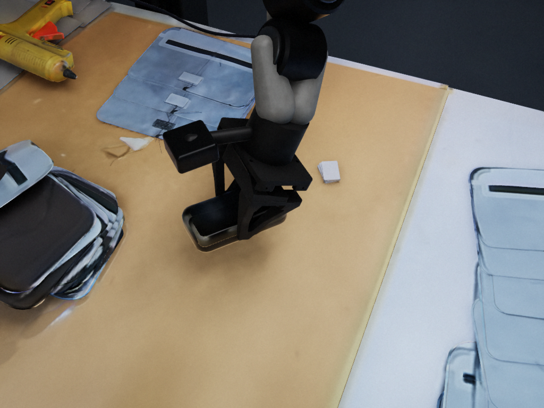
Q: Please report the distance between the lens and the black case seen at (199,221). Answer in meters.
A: around 0.747 metres
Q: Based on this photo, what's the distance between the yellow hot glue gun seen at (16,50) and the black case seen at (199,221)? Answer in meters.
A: around 0.449 metres
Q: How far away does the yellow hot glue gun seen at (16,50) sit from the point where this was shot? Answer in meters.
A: around 0.999 metres
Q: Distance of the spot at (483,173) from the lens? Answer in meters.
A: around 0.896 metres
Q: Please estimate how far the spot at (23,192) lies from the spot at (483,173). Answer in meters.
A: around 0.560 metres
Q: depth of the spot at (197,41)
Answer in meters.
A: around 1.077 metres
